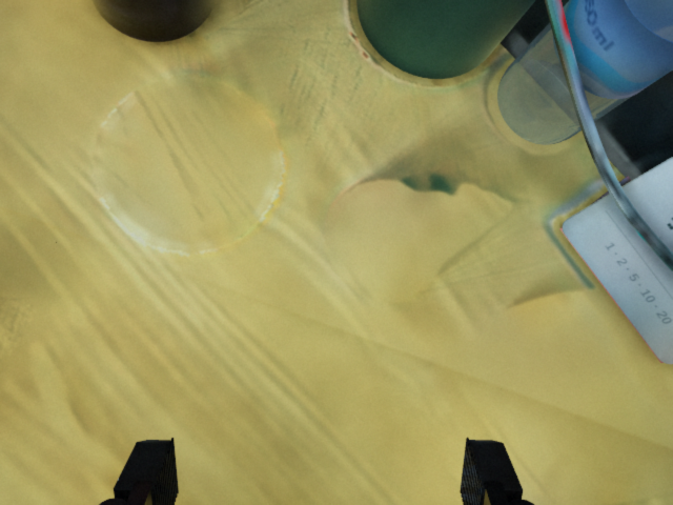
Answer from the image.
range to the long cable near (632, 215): 35.6cm
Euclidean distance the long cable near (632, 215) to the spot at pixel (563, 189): 5.9cm
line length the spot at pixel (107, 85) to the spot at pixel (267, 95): 9.3cm
